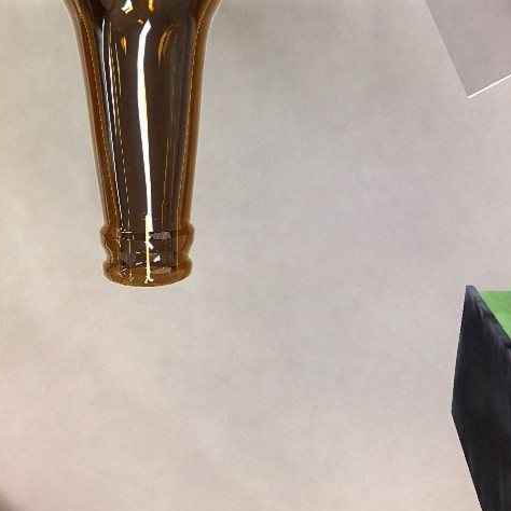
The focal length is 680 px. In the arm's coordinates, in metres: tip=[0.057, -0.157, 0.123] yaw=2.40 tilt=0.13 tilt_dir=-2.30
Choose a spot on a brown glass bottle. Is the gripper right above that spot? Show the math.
Brown glass bottle: pixel (155, 81)
Going straight down, the gripper lands at: (241, 196)
Gap right in the image ≈ -0.020 m
Gap up in the image ≈ 0.038 m
Image right, in the arm's axes = (cos(yaw), sin(yaw)) = (cos(2.40), sin(2.40)) = (-0.737, 0.675)
Image up, in the arm's axes = (-sin(yaw), cos(yaw)) = (-0.675, -0.737)
Move = gap right × image right + gap up × image up = -0.020 × (-0.737, 0.675) + 0.038 × (-0.675, -0.737) = (-0.011, -0.042) m
Target = tip + move = (0.057, -0.157) + (-0.011, -0.042) = (0.046, -0.199) m
Distance to move = √((-0.011)² + (-0.042)²) = 0.043 m
Lined up (within 0.02 m)? 0.043 ≥ 0.02, so no
